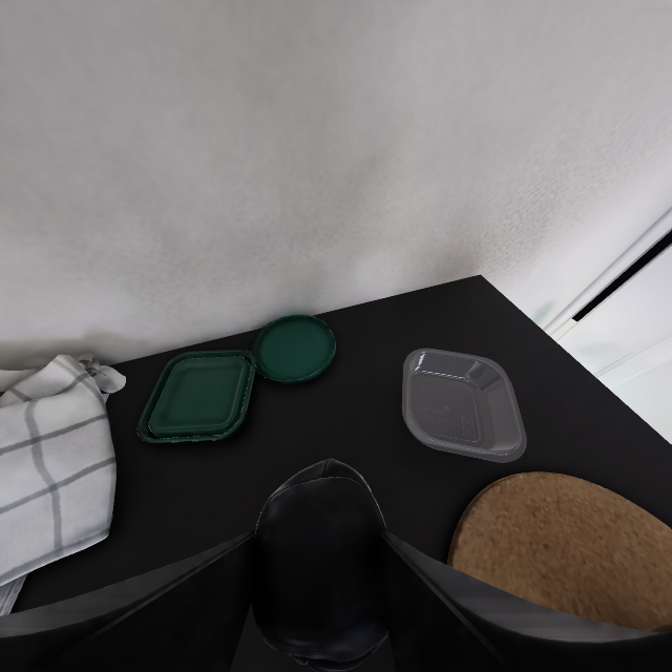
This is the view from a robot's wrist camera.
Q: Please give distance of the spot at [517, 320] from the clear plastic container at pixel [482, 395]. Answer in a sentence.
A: It comes to 125 millimetres.
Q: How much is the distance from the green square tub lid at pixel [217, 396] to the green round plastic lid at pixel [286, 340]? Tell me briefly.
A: Straight line: 87 millimetres.
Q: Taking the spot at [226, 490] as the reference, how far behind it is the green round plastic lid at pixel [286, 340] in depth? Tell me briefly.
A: By about 85 millimetres.
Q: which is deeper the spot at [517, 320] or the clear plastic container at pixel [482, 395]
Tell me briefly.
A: The spot at [517, 320], by depth.
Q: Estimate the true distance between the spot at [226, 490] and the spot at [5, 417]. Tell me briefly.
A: About 160 millimetres apart.
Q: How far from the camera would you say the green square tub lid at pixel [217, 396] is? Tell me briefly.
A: Maybe 229 millimetres.
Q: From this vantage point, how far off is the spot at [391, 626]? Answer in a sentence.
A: It's about 68 millimetres away.
